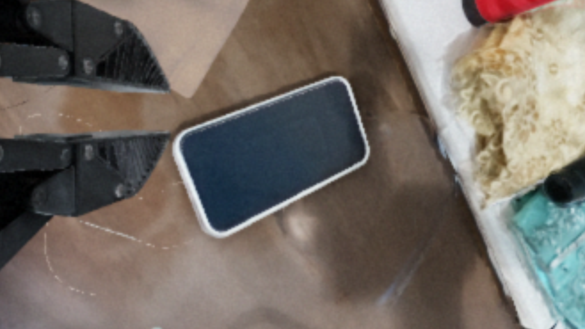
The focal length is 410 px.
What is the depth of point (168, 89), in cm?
18.9
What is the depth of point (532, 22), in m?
0.351
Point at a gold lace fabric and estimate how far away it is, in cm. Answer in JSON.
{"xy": [560, 61], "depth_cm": 36.7}
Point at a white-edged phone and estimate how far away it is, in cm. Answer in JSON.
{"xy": [228, 192], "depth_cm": 28.9}
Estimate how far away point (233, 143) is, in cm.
29.2
